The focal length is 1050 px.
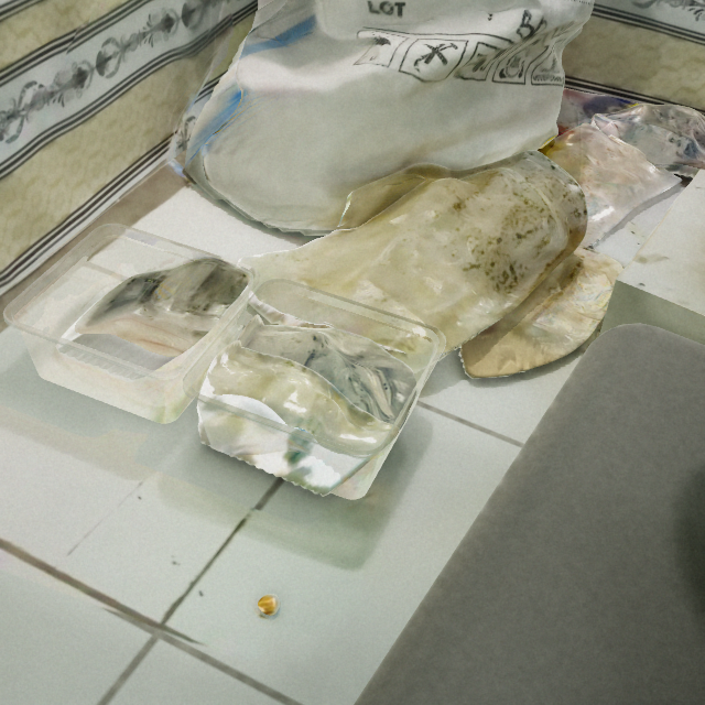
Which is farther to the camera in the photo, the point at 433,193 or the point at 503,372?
the point at 433,193

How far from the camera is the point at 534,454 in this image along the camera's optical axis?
616mm

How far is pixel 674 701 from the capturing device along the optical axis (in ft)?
1.604

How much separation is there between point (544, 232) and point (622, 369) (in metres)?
0.368

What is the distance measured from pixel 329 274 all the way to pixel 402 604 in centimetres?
35.5

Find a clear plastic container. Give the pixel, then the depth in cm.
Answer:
[252,433], 81.3 cm

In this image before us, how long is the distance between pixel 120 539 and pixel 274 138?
1.562 ft

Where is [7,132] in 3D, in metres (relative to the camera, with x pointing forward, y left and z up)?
(0.941, 0.310, 0.197)

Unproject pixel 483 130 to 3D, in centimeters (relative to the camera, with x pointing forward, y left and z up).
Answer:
(109.7, -13.7, 23.2)

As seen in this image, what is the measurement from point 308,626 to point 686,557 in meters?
0.291

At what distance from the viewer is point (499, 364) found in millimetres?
949

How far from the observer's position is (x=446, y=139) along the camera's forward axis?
42.32 inches

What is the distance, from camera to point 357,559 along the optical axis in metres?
0.786

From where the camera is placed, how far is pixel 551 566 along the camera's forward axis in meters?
0.542

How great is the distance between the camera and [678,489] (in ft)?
1.935

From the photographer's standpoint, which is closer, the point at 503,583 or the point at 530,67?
the point at 503,583

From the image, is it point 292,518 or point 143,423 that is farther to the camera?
point 143,423

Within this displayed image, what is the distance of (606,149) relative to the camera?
1.225m
